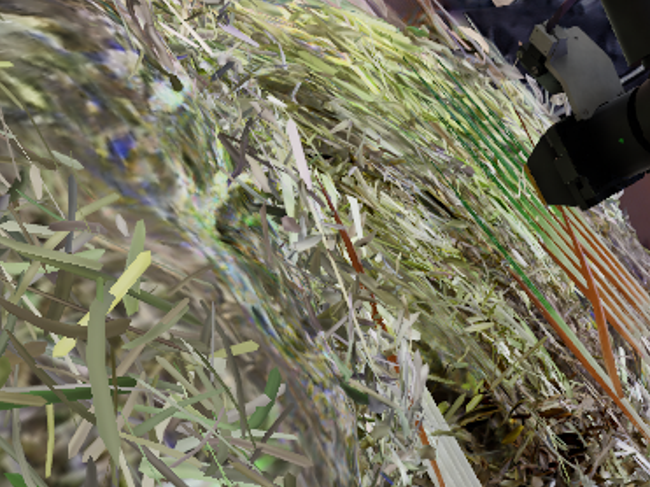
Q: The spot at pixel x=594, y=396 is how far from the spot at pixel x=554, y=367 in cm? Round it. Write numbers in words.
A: Nine centimetres
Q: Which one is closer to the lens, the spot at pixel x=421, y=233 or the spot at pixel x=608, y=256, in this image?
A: The spot at pixel x=421, y=233
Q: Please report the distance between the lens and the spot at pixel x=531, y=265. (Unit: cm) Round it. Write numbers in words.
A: One hundred seventy-four centimetres
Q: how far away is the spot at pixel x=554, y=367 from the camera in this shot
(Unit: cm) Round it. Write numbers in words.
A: One hundred sixty-two centimetres
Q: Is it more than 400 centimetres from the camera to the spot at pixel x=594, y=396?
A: Nope
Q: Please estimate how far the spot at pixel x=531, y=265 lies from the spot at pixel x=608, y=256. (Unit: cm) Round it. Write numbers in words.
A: Thirty-six centimetres
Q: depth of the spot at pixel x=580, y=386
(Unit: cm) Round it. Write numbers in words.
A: One hundred sixty-four centimetres
